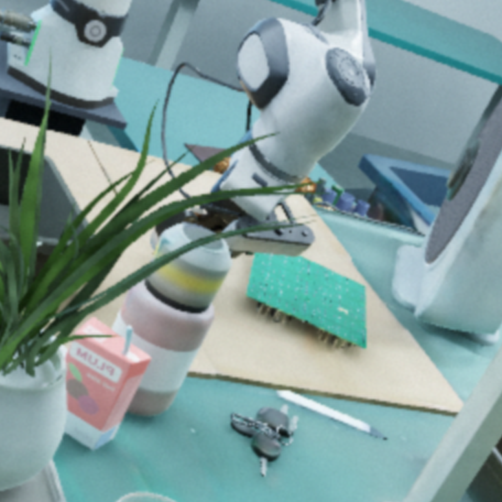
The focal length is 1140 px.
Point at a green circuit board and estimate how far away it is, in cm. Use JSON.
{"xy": [297, 295], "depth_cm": 155.6}
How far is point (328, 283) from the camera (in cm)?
164.2
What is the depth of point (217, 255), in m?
1.119
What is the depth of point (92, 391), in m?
1.082
